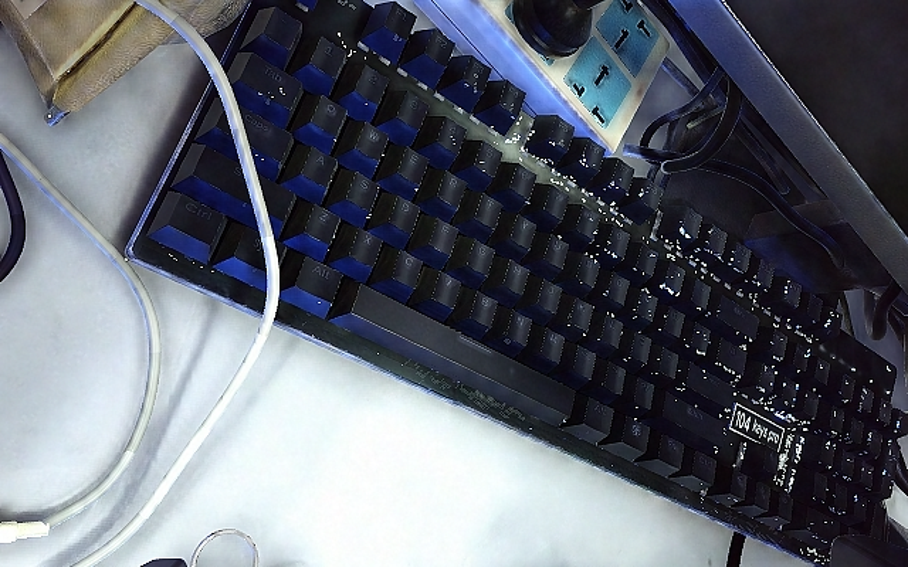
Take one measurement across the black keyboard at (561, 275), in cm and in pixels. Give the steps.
Physical size ≈ 13.3 cm
Opposite edges: (466, 411), (634, 173)
Size in the image = sqrt((634 - 466)^2 + (411 - 173)^2) = 291 px
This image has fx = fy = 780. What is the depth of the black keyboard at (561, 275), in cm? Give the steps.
Depth = focal length * physical size / size in the image = 780 * 13.3 / 291 = 35.6 cm
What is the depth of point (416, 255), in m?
0.311
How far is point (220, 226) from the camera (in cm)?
26.6
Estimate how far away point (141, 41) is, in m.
0.234
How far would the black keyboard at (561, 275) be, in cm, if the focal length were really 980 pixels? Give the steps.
Depth = focal length * physical size / size in the image = 980 * 13.3 / 291 = 44.8 cm
